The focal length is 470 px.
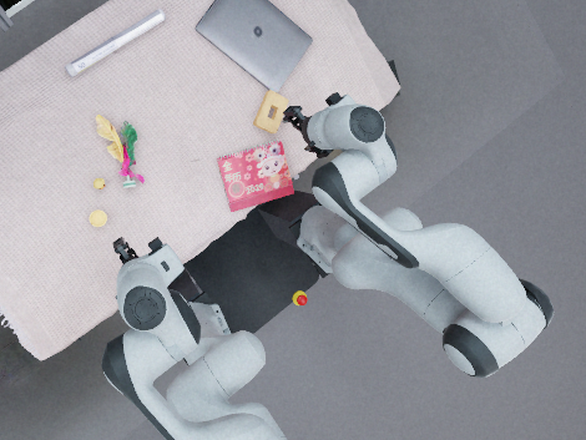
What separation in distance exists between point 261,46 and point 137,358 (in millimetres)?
976

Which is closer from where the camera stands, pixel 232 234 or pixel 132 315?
pixel 132 315

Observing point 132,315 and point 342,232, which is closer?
point 132,315

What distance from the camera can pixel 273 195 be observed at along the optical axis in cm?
146.1

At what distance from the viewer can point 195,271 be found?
1.980 meters

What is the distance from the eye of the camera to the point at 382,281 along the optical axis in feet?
3.757

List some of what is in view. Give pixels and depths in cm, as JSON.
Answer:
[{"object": "colourful feather shuttlecock", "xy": [116, 145], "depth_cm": 125.2}, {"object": "red calendar", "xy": [267, 165], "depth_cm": 143.7}, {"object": "grey laptop", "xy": [230, 29], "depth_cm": 132.9}, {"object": "long silver tube", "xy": [75, 64], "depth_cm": 116.8}, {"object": "yellow sponge block", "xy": [264, 124], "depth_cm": 139.6}]

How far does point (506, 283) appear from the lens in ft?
2.874

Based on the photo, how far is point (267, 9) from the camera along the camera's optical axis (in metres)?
1.361

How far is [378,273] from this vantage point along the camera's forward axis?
45.01 inches

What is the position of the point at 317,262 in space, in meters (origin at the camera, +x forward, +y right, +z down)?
(1.537, 0.075, 0.134)

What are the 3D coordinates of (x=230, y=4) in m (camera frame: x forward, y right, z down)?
(1.318, -0.181, -0.638)

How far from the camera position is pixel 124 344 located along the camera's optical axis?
785 millimetres

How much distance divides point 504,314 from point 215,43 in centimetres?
99.5

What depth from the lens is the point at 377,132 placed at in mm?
889

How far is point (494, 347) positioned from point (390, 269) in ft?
0.888

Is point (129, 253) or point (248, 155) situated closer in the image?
point (129, 253)

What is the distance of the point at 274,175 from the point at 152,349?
780mm
